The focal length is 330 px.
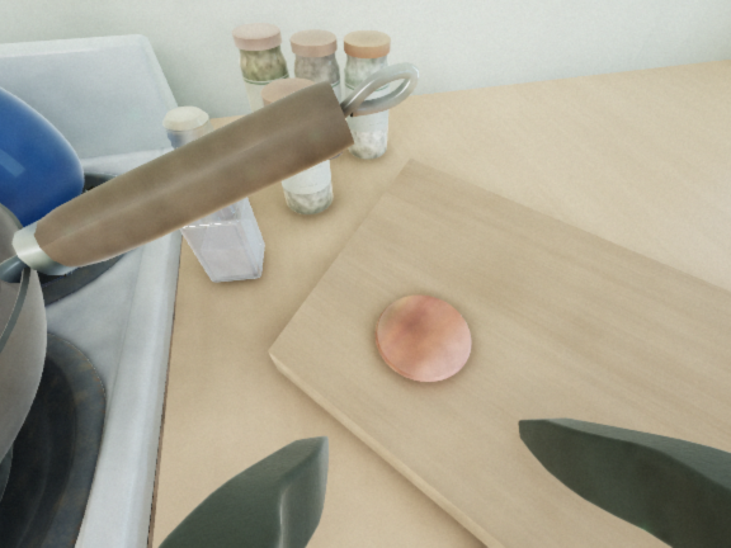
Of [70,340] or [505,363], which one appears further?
[70,340]

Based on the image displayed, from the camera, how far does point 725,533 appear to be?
0.213 ft

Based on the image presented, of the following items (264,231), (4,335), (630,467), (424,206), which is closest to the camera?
(630,467)

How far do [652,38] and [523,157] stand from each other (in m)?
0.38

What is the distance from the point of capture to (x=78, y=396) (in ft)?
0.71

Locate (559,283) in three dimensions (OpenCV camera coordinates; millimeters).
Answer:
(144, 7, 242)

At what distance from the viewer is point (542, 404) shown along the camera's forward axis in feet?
0.62

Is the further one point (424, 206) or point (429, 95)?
point (429, 95)

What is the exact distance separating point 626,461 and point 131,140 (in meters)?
0.49

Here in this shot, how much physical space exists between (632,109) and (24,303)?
2.218ft

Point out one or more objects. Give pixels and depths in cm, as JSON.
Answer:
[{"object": "reddish-brown disc", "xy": [408, 346], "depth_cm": 20.5}]

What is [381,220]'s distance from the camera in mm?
286

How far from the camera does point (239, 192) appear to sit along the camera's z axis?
0.505 feet

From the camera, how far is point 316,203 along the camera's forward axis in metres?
0.32

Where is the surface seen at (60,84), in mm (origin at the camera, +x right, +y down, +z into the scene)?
(-306, -191, 343)

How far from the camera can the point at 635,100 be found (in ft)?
1.60

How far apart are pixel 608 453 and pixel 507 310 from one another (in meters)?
0.14

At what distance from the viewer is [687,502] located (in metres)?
0.07
